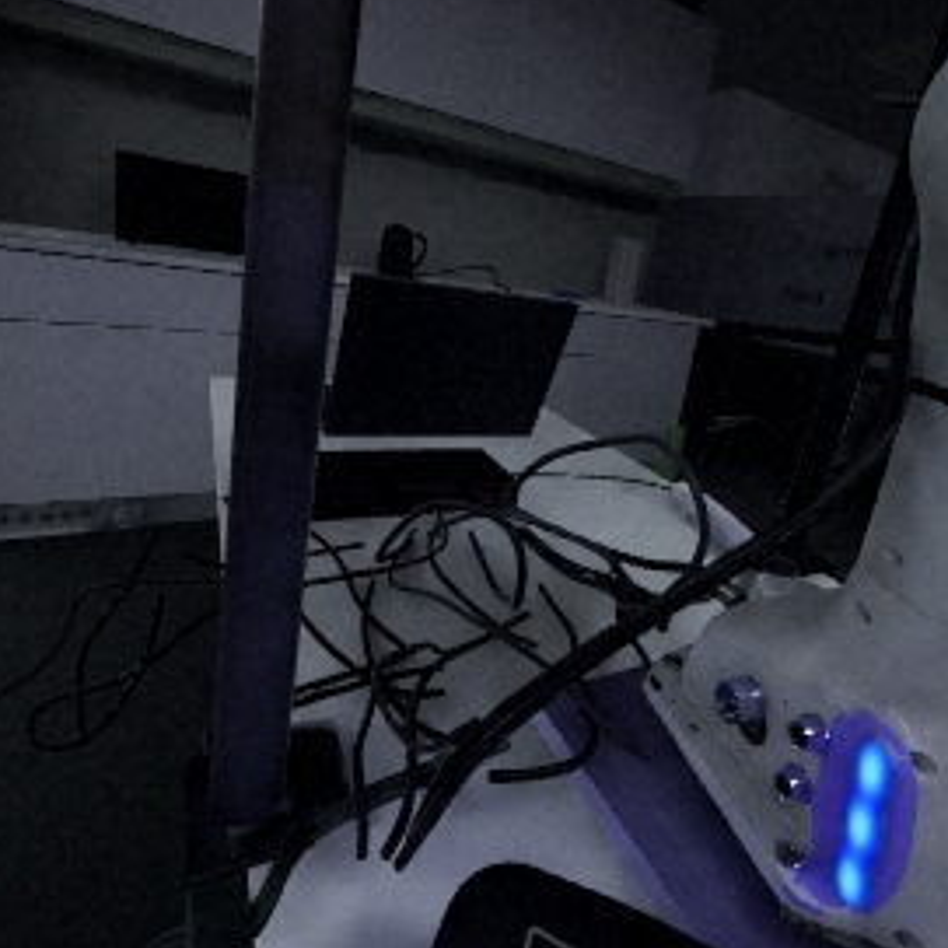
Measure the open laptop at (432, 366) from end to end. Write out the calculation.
Real span ≈ 33.9 cm
Edge pixels: (336, 353), (552, 383)
Apparent span = √((552 - 336)² + (383 - 353)²) = 218 px
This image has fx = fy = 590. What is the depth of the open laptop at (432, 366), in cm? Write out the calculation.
Distance from the camera = focal length × real span / apparent span = 590 × 33.9 / 218 = 91.7 cm
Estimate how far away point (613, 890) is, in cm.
29.0
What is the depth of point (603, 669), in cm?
45.0
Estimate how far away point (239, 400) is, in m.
0.239
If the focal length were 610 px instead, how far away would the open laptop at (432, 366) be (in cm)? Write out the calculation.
Distance from the camera = focal length × real span / apparent span = 610 × 33.9 / 218 = 94.9 cm
